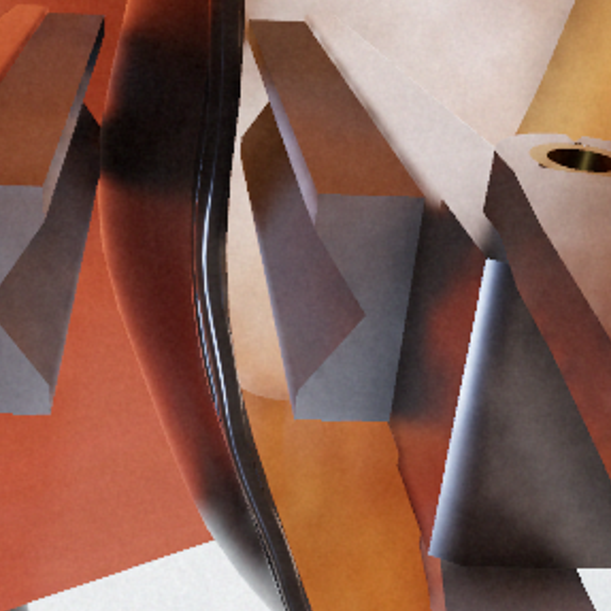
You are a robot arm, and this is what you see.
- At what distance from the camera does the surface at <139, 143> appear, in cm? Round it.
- Somewhere near 10 cm.
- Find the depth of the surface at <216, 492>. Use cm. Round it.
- It's 12 cm away.
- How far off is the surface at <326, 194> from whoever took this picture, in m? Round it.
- The depth is 0.06 m.
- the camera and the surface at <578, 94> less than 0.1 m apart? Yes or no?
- No.
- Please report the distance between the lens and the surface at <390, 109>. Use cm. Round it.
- Its depth is about 8 cm.
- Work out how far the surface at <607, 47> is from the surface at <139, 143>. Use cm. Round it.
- It comes to 8 cm.
